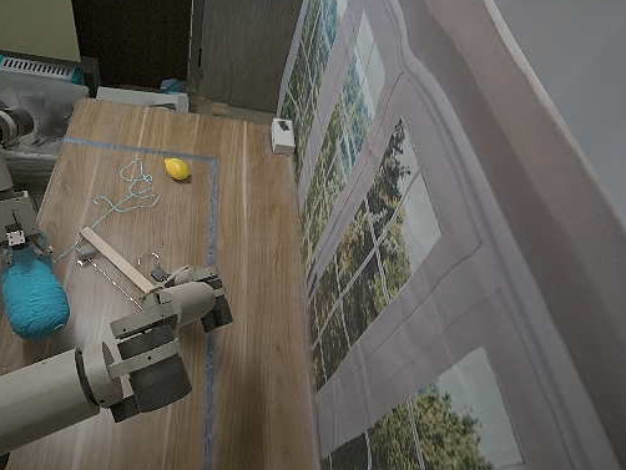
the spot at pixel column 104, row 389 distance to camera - 23.9 inches.
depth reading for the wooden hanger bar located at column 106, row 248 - 47.4 inches.
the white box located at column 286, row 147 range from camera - 62.6 inches.
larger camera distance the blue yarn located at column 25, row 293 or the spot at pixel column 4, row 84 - The spot at pixel column 4, row 84.
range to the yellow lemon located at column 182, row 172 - 54.8 inches.
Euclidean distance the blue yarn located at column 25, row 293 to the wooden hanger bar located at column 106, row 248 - 12.7 inches.
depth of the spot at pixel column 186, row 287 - 30.9 inches.
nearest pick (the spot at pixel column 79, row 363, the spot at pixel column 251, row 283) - The spot at pixel column 79, row 363.
